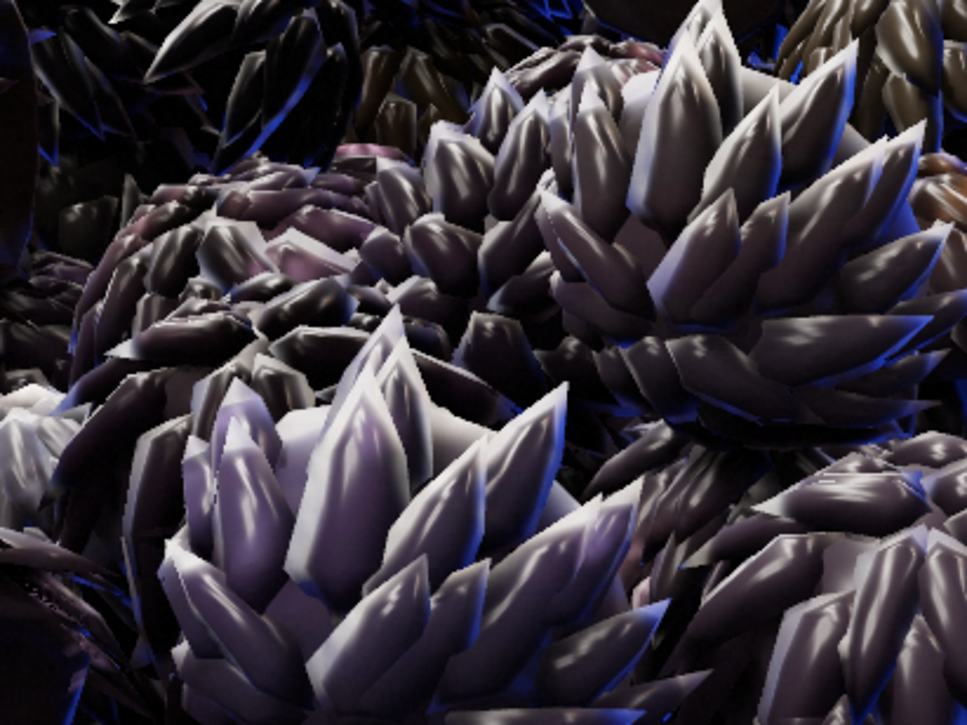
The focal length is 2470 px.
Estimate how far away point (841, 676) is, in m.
0.28
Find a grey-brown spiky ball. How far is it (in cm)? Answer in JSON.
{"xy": [742, 245], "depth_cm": 31.3}
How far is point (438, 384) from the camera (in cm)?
34.0
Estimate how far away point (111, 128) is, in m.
0.51
